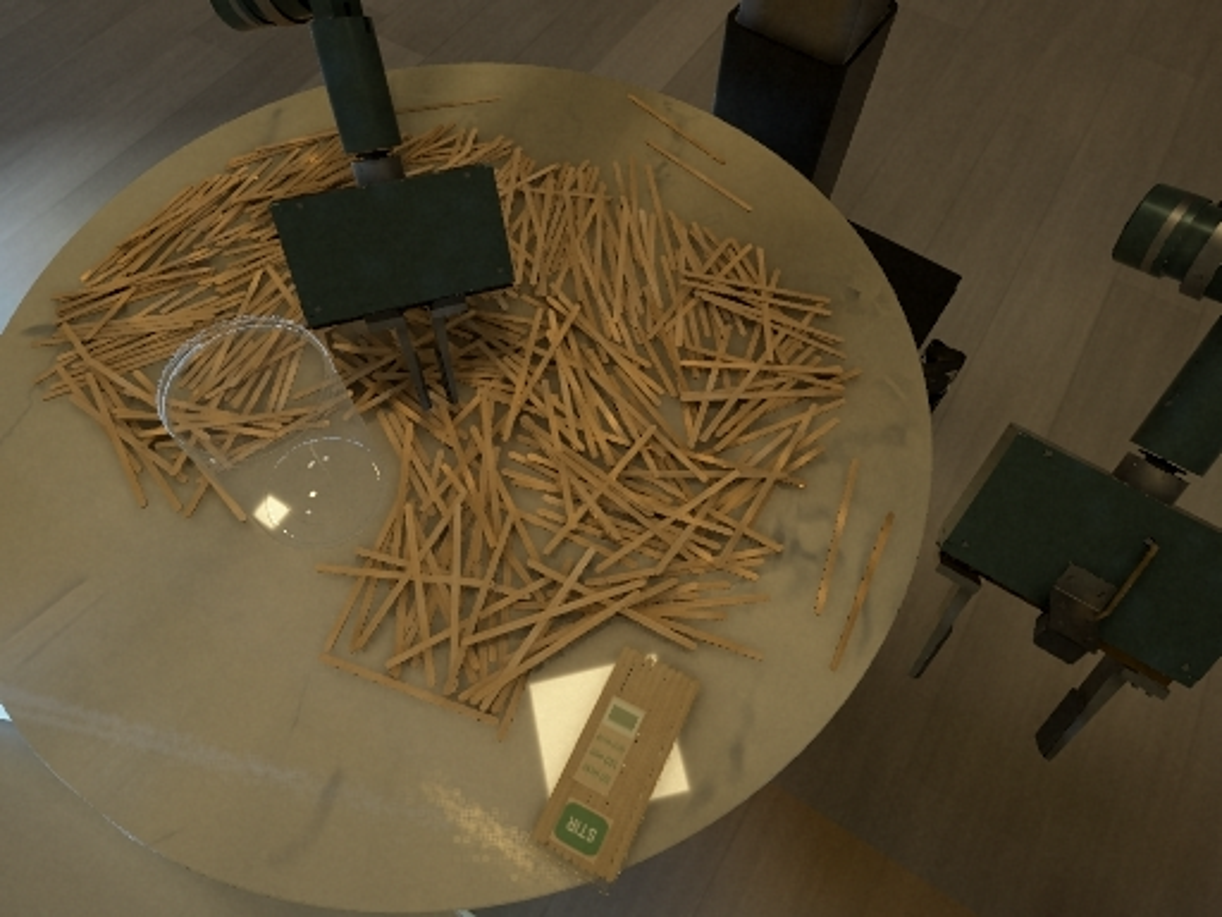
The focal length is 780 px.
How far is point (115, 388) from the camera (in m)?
0.649
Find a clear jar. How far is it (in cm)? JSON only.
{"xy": [282, 450], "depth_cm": 46.3}
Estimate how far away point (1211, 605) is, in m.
0.424
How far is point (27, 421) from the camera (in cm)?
63.6
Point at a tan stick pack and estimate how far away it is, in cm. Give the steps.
Position in the image: (621, 755)
Opposite edges: (565, 871), (668, 663)
Span in the image = sqrt((668 - 565)^2 + (871 - 663)^2) = 232 px
Real span ≈ 14.5 cm
Depth = focal length * real span / span in the image = 780 * 14.5 / 232 = 48.8 cm
